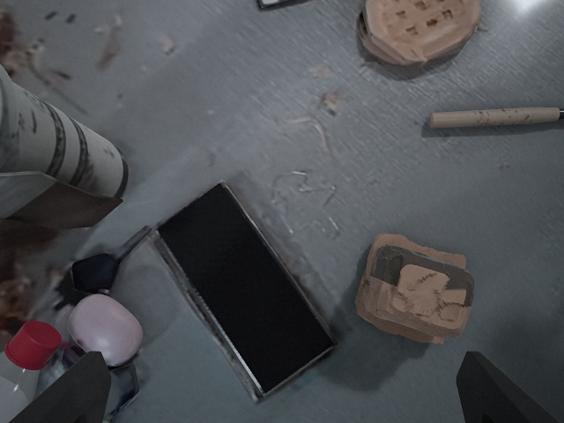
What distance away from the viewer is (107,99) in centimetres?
37.3

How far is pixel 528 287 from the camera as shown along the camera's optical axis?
315mm

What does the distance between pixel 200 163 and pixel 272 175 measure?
0.217 feet

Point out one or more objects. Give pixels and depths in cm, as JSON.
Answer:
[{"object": "tan carved block", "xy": [393, 277], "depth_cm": 25.3}, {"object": "black smartphone", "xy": [248, 280], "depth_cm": 32.9}]

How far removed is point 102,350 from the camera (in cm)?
31.8

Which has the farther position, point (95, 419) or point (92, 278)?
point (92, 278)

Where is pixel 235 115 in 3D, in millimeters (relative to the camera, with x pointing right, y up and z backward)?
(-41, 86, -358)

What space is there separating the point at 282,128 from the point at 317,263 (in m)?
0.121

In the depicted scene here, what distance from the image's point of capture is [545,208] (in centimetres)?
32.0

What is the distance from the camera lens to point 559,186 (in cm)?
32.1

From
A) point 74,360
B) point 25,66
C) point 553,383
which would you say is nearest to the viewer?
point 553,383

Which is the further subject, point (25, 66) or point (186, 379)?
point (25, 66)

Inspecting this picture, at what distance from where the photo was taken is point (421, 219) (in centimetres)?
33.0

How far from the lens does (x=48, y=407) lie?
8.6 centimetres

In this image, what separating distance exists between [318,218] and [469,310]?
13.7 centimetres

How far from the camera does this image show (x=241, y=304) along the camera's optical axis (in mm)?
328

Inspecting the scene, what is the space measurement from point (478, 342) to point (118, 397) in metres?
0.295

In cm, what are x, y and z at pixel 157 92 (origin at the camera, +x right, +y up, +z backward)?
(-11.5, 11.0, -36.8)
